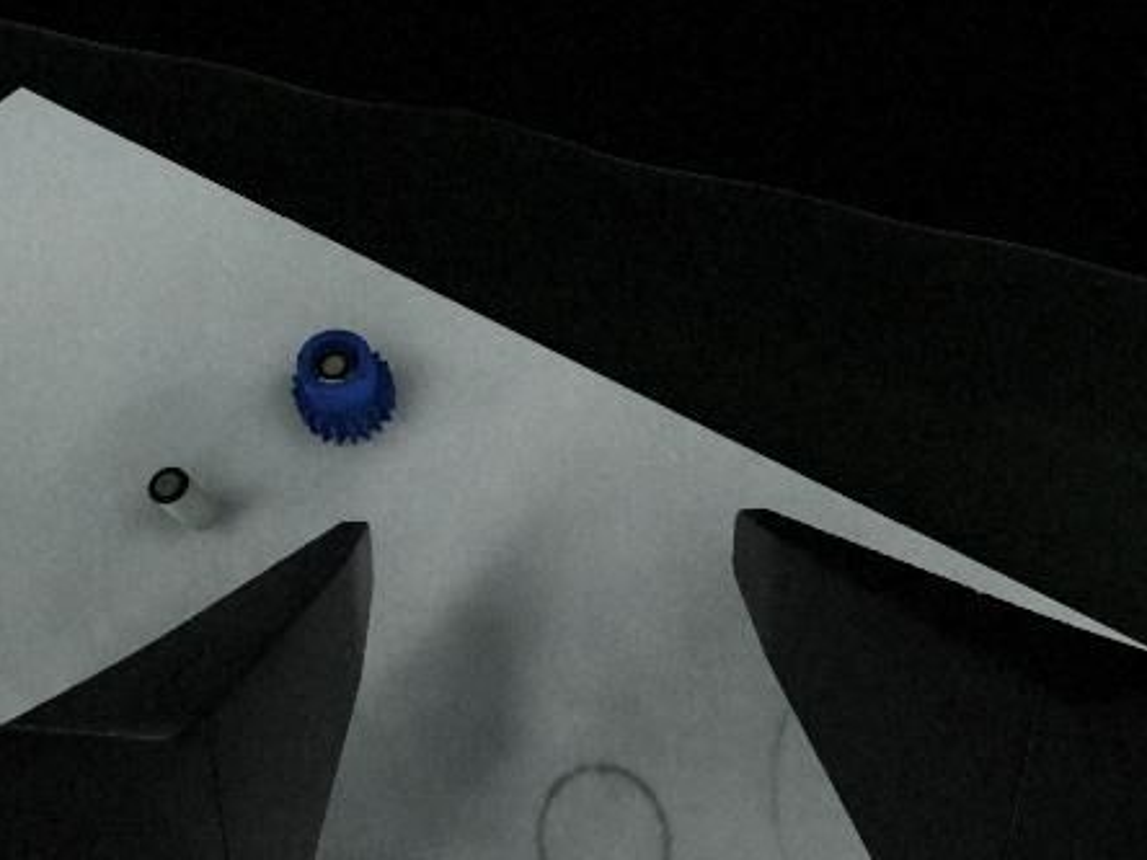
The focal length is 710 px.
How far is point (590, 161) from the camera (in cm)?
21.3
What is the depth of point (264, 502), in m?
0.157
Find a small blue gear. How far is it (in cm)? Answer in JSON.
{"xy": [362, 388], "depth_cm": 15.2}
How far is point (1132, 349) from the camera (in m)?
0.182
